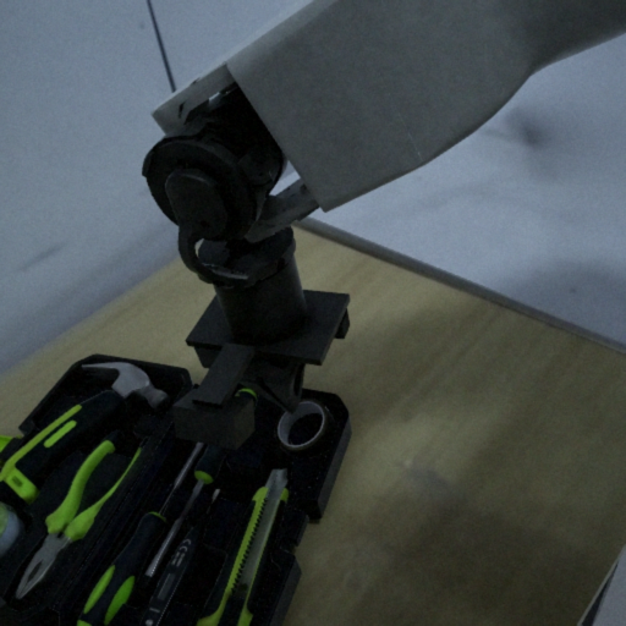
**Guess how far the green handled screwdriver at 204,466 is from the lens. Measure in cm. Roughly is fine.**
That's 48 cm.

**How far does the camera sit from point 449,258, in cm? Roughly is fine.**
Point 449,258 sits about 68 cm away.

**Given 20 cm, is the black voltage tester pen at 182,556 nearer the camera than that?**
No.

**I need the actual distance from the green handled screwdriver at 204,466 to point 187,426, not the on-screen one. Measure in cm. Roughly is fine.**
About 15 cm, straight-line.

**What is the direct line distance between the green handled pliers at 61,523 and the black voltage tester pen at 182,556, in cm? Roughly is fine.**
I get 12 cm.

